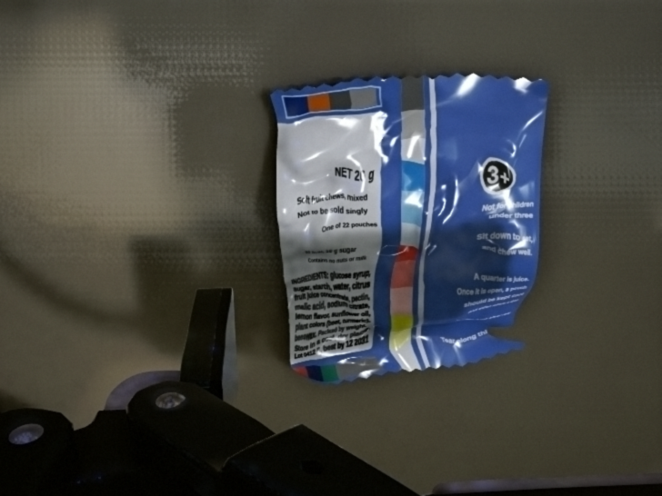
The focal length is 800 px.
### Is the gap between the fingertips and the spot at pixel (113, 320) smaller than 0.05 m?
No

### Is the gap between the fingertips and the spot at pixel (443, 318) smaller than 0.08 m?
Yes

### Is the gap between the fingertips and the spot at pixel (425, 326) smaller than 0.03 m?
No

